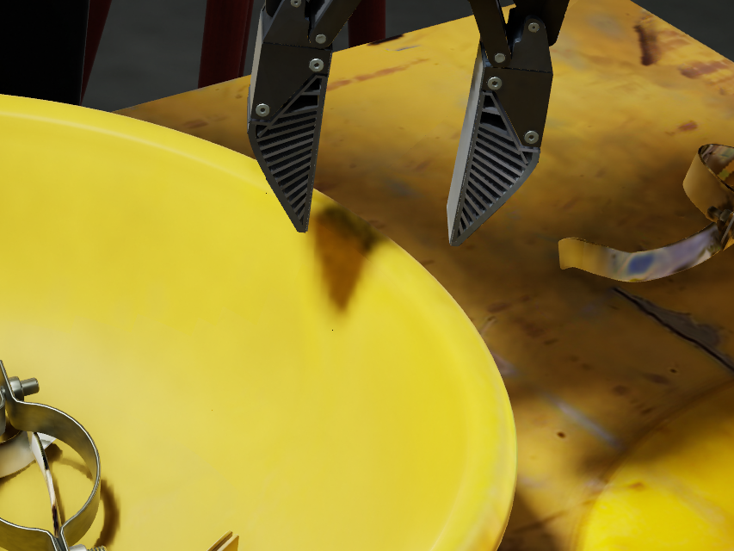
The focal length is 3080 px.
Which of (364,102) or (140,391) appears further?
(364,102)

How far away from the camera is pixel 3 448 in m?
1.14

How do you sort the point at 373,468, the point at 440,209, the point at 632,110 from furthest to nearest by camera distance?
1. the point at 632,110
2. the point at 440,209
3. the point at 373,468

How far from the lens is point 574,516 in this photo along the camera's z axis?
3.945 feet

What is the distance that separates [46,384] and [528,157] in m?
0.22

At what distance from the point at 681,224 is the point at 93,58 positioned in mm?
1704

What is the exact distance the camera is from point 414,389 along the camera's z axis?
108.1 cm

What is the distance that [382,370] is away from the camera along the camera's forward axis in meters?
1.10

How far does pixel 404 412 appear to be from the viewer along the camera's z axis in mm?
1081

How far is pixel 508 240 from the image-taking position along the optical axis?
137.8 centimetres

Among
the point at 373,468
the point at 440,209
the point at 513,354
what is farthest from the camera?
the point at 440,209

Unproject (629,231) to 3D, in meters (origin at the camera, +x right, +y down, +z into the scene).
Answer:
(0.119, -0.020, 1.399)

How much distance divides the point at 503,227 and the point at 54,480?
1.027 feet

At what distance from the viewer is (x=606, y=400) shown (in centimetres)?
127.6

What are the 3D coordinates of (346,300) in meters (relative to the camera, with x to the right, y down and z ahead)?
(-0.008, 0.009, 1.122)

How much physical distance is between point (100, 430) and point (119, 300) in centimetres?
5.1

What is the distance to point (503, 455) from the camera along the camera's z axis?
1019mm

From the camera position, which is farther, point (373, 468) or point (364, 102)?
point (364, 102)

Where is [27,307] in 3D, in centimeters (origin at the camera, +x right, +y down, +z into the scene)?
(-13.0, 1.2, 117.8)

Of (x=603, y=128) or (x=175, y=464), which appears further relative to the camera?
(x=603, y=128)

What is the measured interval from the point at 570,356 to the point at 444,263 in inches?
3.29

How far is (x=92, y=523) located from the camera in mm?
1136

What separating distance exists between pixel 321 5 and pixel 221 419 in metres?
0.18
